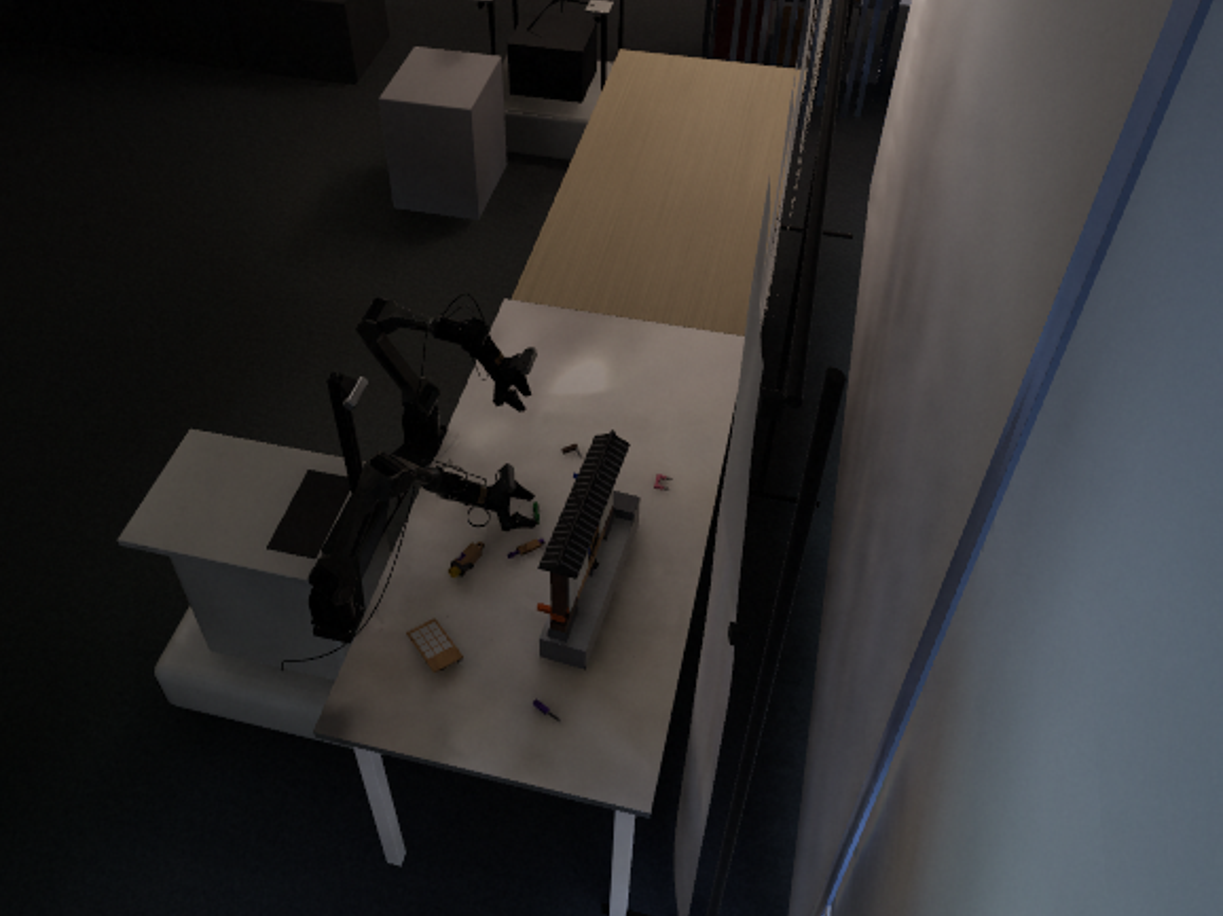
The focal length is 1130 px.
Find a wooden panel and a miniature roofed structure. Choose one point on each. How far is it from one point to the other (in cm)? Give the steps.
Wooden panel: at (434, 656), depth: about 255.1 cm
Miniature roofed structure: at (614, 513), depth: about 274.6 cm
Gap across the image: about 51.7 cm
Depth gap = 274.6 - 255.1 = 19.5 cm
Total distance = sqrt(gap across the image^2 + depth gap^2) = sqrt(51.7^2 + 19.5^2) = 55.3 cm
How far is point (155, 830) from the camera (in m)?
3.087
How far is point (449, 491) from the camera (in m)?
2.701
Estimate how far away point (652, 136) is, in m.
4.058
